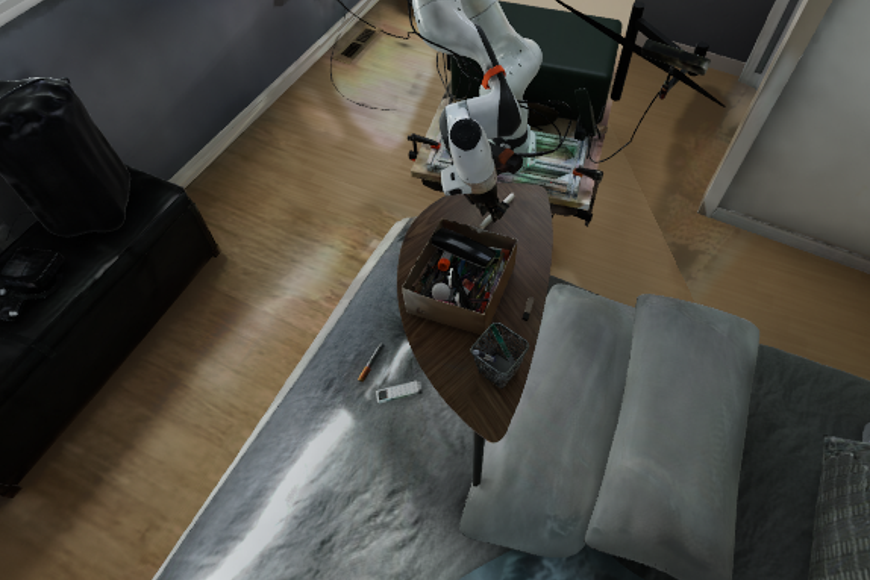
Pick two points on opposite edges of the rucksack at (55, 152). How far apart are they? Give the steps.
True size ≈ 33.6 cm
Endpoints: (13, 189), (93, 121)
Size in pixels = √((93 - 13)² + (189 - 121)²) = 105 px
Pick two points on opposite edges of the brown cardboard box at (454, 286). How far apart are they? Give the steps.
True size ≈ 25.3 cm
Endpoints: (442, 323), (474, 227)
Size in pixels = √((474 - 442)² + (323 - 227)²) = 101 px
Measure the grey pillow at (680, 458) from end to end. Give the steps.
True size ≈ 72.6 cm
Endpoints: (656, 569), (713, 307)
Size in pixels = √((713 - 656)² + (569 - 307)²) = 268 px
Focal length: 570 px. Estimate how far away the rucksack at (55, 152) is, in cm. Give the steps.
Distance from the camera = focal length × true size / size in pixels = 570 × 33.6 / 105 = 182.4 cm
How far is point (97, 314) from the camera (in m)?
2.075
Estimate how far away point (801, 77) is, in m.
2.143
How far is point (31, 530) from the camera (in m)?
1.961
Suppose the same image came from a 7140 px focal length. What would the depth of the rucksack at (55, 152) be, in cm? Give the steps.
Distance from the camera = focal length × true size / size in pixels = 7140 × 33.6 / 105 = 2284.8 cm
